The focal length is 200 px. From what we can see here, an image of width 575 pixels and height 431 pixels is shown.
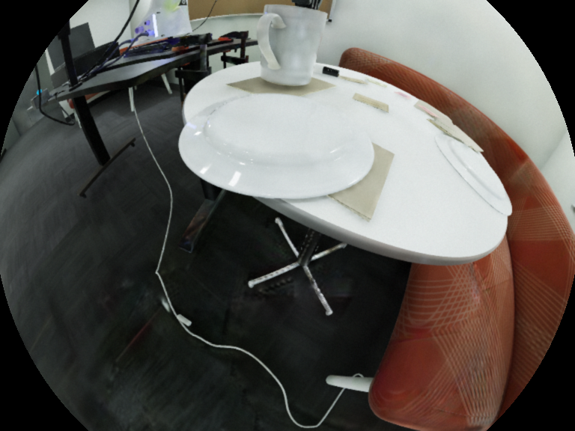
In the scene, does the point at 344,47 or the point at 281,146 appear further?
the point at 344,47

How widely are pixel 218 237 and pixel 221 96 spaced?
74.9 centimetres

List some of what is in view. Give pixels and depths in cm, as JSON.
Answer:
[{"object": "small brown packet", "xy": [374, 102], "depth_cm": 28.1}, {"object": "flat beige rectangle", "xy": [363, 197], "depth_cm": 13.6}, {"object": "white plate", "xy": [296, 150], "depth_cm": 14.1}, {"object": "white mug", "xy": [286, 40], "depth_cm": 19.5}]

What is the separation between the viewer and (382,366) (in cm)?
34.1

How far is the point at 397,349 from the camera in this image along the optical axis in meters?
0.343

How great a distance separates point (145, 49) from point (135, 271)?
87.0 cm

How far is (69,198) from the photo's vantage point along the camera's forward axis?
85.9cm

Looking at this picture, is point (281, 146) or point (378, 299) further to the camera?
point (378, 299)

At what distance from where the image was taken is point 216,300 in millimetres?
720

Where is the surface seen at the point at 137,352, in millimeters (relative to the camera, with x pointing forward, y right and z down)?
(513, -598, 547)

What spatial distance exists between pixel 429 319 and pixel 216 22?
2.293m

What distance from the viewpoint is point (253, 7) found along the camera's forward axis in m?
0.909

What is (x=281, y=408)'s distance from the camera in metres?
0.492

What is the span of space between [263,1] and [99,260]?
6.323 ft

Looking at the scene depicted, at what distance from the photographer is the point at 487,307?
0.343m

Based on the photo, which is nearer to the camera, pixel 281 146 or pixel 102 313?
pixel 281 146

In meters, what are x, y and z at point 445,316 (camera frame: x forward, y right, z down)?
(0.342, 0.386, 0.247)

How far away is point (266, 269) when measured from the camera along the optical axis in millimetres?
830
